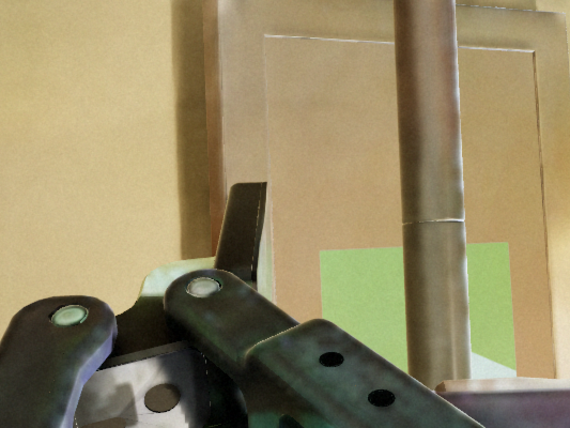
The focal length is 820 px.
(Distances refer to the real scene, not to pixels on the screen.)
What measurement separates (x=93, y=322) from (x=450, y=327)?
0.139 m

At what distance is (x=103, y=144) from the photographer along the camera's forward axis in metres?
0.400

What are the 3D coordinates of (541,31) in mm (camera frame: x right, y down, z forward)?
(149, -106, 473)

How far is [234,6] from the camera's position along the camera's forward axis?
40.7 centimetres

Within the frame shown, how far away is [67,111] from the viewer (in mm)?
396

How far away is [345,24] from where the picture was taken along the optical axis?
16.86 inches

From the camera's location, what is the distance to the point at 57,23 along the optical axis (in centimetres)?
39.8

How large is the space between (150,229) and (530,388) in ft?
1.056

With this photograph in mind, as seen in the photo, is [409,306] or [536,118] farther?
[536,118]

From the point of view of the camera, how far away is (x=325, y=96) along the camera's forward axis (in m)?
0.423

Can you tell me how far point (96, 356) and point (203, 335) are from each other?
14mm

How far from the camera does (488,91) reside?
0.458 m

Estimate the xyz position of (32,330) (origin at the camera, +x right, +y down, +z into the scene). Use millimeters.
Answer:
(-34, 15, 109)

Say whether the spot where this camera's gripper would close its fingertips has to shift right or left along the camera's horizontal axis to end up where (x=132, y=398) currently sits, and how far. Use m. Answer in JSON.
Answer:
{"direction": "left", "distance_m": 0.056}

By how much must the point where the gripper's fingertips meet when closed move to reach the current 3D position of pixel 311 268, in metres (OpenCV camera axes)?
(-0.022, 0.031, 0.241)

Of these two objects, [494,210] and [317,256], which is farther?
[494,210]

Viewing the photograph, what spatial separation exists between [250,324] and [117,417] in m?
0.025

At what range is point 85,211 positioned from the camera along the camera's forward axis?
1.295 ft

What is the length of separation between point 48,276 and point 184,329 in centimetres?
29.1

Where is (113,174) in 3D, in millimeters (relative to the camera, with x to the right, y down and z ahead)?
(-84, -19, 401)

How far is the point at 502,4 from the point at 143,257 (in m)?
0.264

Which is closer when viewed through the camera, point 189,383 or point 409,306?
point 189,383

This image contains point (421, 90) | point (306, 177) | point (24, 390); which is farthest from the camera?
point (306, 177)

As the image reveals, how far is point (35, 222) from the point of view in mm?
386

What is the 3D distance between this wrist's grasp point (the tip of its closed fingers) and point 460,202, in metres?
0.063

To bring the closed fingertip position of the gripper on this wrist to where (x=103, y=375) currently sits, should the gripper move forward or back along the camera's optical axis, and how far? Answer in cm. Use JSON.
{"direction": "back", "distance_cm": 6.0}

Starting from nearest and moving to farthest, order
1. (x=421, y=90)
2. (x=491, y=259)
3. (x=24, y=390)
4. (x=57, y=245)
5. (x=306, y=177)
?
(x=24, y=390) < (x=421, y=90) < (x=57, y=245) < (x=306, y=177) < (x=491, y=259)
